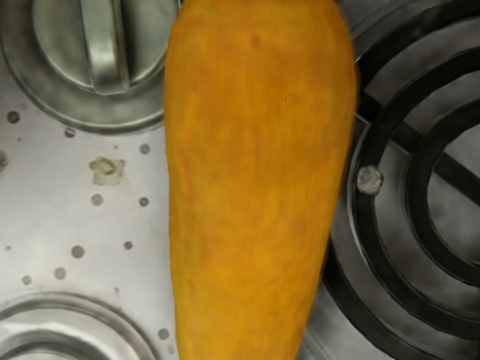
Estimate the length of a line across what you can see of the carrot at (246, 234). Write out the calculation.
Real span ~ 3.5 cm
Opposite edges: (163, 234), (332, 234)
Apparent span = 332 - 163 = 169 px
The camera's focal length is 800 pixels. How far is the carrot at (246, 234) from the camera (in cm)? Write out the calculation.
Depth = focal length * real span / apparent span = 800 * 3.5 / 169 = 16.6 cm
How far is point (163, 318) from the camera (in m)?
0.202
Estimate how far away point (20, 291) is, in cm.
20.1
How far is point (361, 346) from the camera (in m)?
0.195
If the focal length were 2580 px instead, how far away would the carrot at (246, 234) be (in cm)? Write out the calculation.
Depth = focal length * real span / apparent span = 2580 * 3.5 / 169 = 53.4 cm
